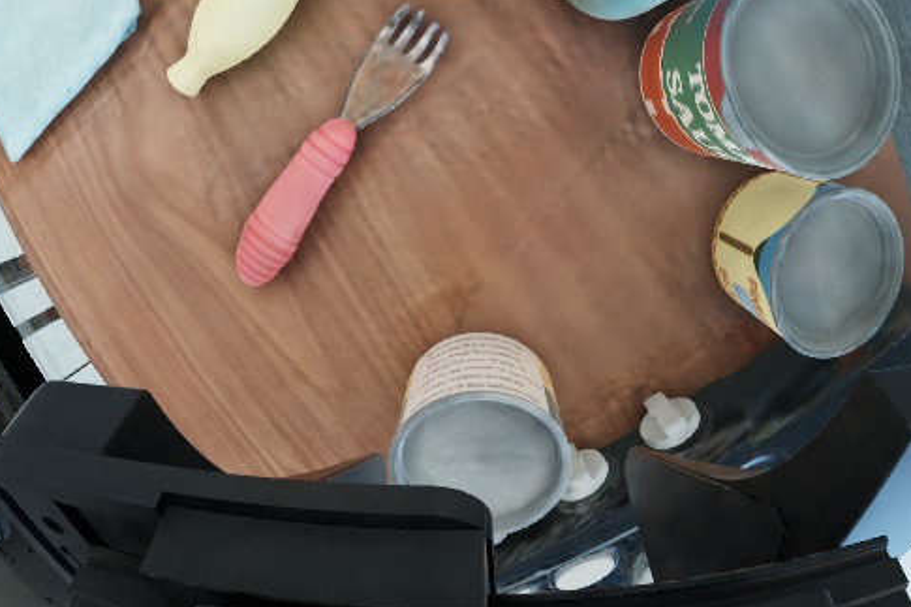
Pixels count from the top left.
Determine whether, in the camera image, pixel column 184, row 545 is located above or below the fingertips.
Below.
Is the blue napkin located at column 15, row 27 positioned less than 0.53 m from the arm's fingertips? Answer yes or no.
Yes.
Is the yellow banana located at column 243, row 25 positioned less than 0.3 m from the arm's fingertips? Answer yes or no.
Yes.
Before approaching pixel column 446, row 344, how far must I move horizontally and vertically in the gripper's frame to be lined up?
0.023 m left, then 0.012 m down.
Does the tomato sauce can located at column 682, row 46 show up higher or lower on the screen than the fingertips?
Higher.
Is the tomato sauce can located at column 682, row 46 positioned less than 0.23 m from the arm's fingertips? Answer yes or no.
Yes.
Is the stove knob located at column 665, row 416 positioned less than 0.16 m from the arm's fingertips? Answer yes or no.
Yes.
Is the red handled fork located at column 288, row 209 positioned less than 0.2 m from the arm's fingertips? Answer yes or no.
Yes.
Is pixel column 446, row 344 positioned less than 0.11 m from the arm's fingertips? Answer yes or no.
Yes.
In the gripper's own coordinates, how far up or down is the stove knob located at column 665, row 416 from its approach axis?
0.035 m down.
